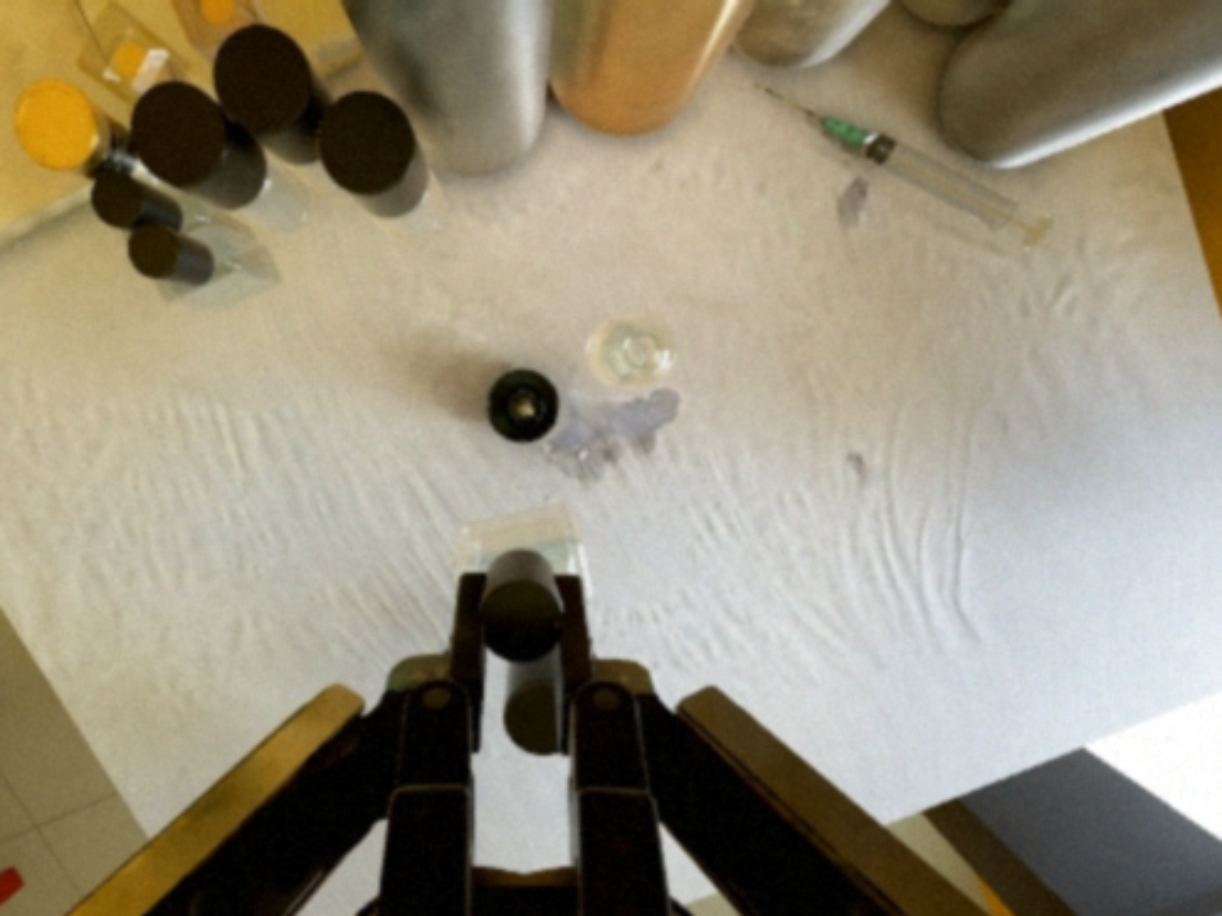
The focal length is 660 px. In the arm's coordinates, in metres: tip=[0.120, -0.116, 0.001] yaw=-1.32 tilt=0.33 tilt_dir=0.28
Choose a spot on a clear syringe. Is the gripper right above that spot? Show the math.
Clear syringe: pixel (996, 213)
Spot straight below the gripper: (520, 589)
Error right in the picture ≈ 0.212 m
Error up in the picture ≈ 0.124 m
Picture right, in the arm's axes = (cos(yaw), sin(yaw)) = (cos(-1.32), sin(-1.32)) = (0.248, -0.969)
Picture up, in the arm's axes = (-sin(yaw), cos(yaw)) = (0.969, 0.248)
Move = error right · picture right + error up · picture up = 0.212 · (0.248, -0.969) + 0.124 · (0.969, 0.248) = (0.173, -0.175) m
Target = tip + move = (0.120, -0.116) + (0.173, -0.175) = (0.293, -0.291) m
Length of the move = √(0.173² + (-0.175)²) = 0.246 m
Lined up (within 0.02 m)? 0.246 ≥ 0.02, so no
